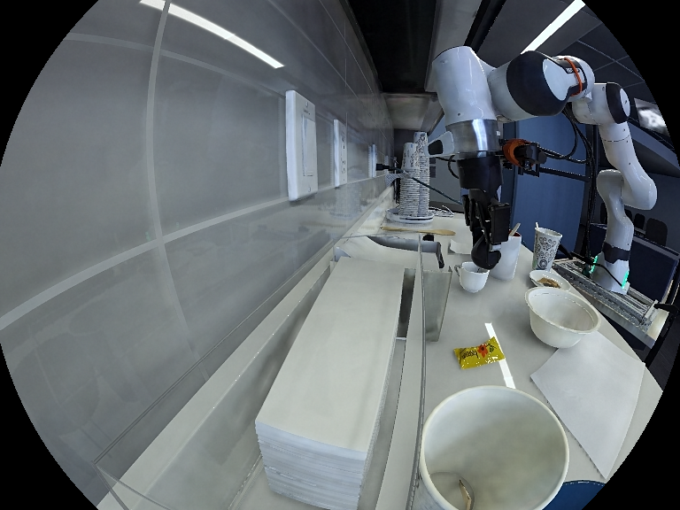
(1) Report the depth value at the white napkin seen at (573, 395). Reply in plain English.
Solution: It's about 7 inches away.
(2) Looking at this photo, is the yellow packet seen at (490, 350) or the white tea cup seen at (468, 281) farther from where the picture was taken? Reply in plain English.
Solution: The white tea cup, it's more distant.
(3) Seen from the camera, which is farther off, the white bowl seen at (572, 315) or point (268, 442)? Reply in plain English.
Solution: The white bowl seen at (572, 315), I'd say.
(4) I'd like the distance from the camera to point (456, 129). Reply in plain English.
Solution: About 11 inches.
(5) how far is it the white tea cup seen at (468, 281) to the white paper cup seen at (547, 239)
Reply in plain English.
Solution: About 12 inches apart.
(6) Which of the white paper cup seen at (547, 239) and point (178, 181) is at the front, depth-wise? Reply in plain English.
Solution: Point (178, 181), I think.
(7) How long would a straight line from the yellow packet seen at (490, 350) to the white napkin seen at (573, 395) be? Reply in plain English.
Solution: Around 6 inches, point to point.
(8) Checking: how far is point (336, 465) from my camera right now? Reply in plain English.
Solution: I'd estimate 3 inches.
